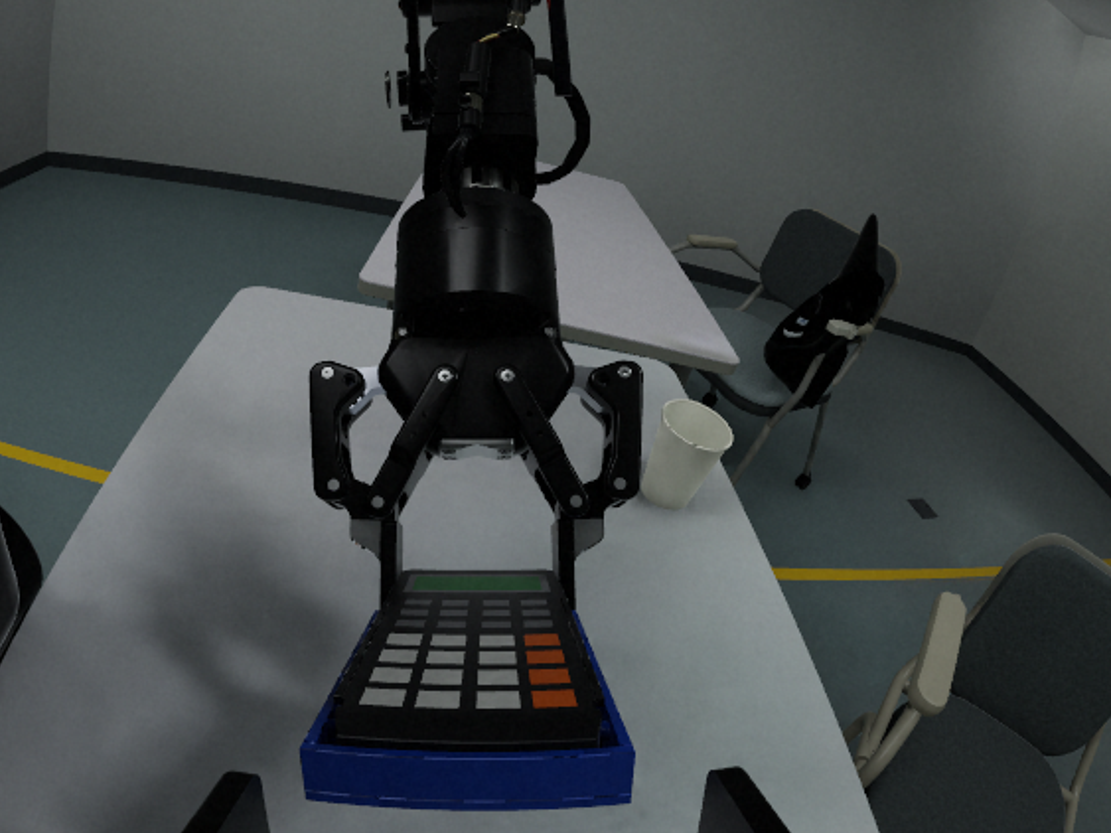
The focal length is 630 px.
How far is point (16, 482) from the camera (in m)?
1.256
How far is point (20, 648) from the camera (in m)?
0.301
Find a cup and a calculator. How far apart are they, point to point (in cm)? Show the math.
Cup: at (693, 427), depth ~ 60.6 cm
Calculator: at (470, 642), depth ~ 17.0 cm
Gap in the image plane ~ 21.3 cm
Depth gap = 60.6 - 17.0 = 43.6 cm
Straight-line distance = sqrt(gap in the image plane**2 + depth gap**2) = sqrt(21.3**2 + 43.6**2) = 48.5 cm
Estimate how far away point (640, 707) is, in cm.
38.5
